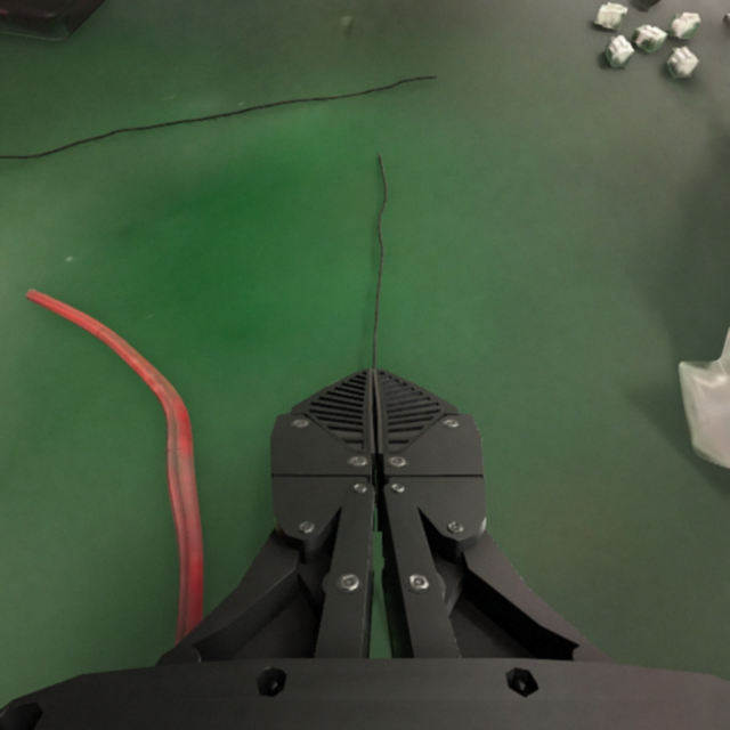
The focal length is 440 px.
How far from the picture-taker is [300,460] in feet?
0.365

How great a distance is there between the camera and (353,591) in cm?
7.1

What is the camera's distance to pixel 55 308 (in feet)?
0.691

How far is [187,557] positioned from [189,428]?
0.051 meters

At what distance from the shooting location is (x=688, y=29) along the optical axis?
30.9 centimetres

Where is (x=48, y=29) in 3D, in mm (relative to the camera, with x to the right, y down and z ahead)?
(-226, -240, 315)

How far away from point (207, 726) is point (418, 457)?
0.078 meters

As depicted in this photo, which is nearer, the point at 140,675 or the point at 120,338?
the point at 140,675

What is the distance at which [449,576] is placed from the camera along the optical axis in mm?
83

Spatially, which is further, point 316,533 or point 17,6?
point 17,6

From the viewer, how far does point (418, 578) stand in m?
0.073

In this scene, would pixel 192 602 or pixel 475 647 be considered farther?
pixel 192 602

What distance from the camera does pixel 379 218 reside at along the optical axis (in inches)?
9.39

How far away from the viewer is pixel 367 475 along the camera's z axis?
105mm

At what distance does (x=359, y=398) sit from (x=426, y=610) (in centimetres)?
8.6

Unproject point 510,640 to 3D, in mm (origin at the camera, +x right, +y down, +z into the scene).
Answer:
(25, 47, 75)
